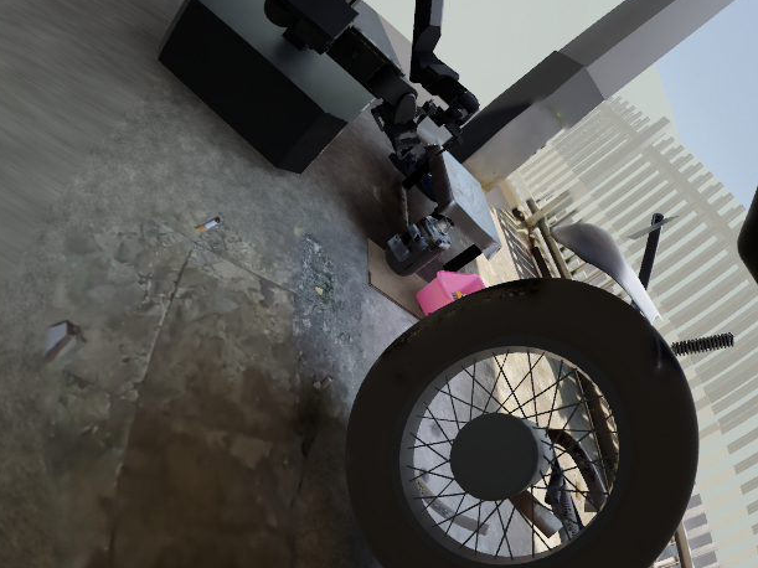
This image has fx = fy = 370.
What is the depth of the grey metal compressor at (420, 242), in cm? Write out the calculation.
True size ≈ 23.3 cm
Opposite edges: (388, 265), (452, 220)
Size in pixels = sqrt((452 - 388)^2 + (265 - 220)^2) = 78 px
Depth = focal length * true size / size in pixels = 370 * 23.3 / 78 = 110.5 cm
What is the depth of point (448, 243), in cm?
106.5
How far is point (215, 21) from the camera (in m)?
0.705
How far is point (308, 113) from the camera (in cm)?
82.7
